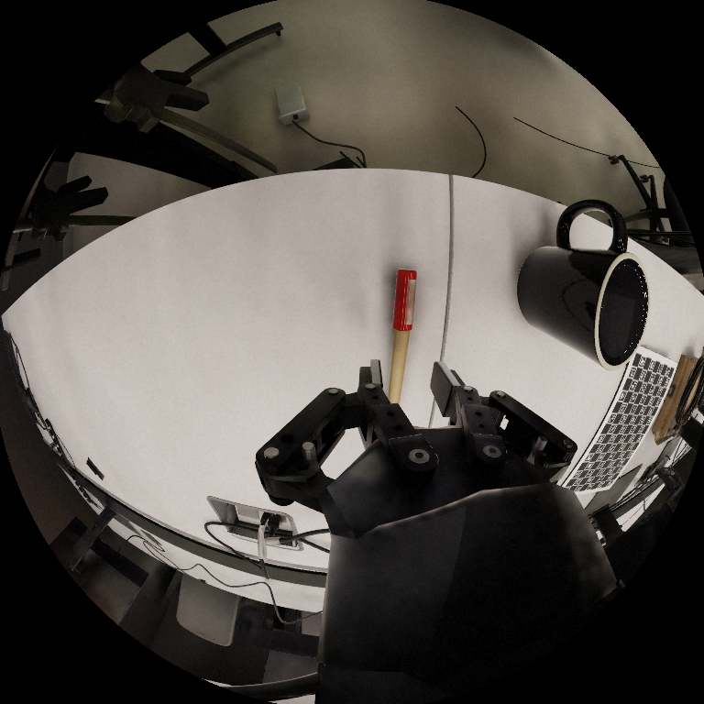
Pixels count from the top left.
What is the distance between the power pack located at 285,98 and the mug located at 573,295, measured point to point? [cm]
111.3
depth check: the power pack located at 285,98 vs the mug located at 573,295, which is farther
power pack
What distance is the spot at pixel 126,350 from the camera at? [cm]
23.3
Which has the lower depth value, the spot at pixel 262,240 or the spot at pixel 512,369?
spot at pixel 262,240
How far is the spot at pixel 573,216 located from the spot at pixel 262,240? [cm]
26.9
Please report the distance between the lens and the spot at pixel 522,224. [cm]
16.2
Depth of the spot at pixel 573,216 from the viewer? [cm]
12.7
